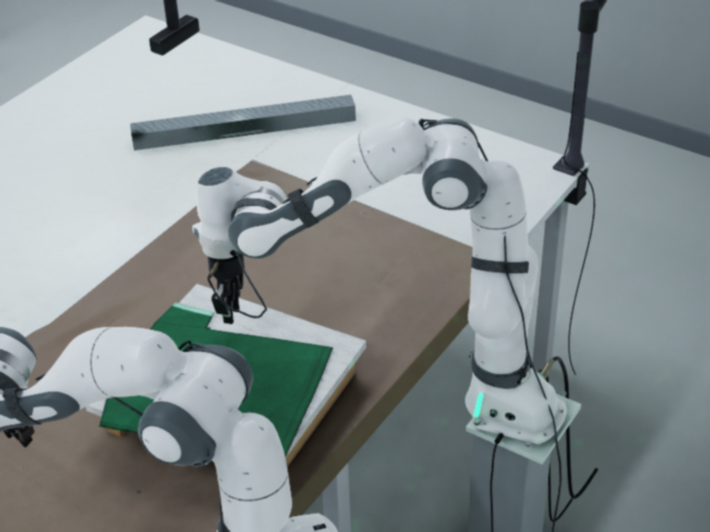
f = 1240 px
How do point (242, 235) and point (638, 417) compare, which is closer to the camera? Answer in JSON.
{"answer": "point (242, 235)"}
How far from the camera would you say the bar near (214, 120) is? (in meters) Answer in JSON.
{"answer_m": 3.41}
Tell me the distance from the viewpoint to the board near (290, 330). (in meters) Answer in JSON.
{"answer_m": 2.69}
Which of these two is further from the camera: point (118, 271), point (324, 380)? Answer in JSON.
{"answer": "point (118, 271)"}
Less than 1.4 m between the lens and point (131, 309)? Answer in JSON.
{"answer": false}
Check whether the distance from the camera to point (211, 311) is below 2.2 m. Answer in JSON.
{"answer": false}
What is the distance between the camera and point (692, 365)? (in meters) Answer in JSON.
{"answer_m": 3.76}
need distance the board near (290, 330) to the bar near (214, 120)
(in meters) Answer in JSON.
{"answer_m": 0.93}
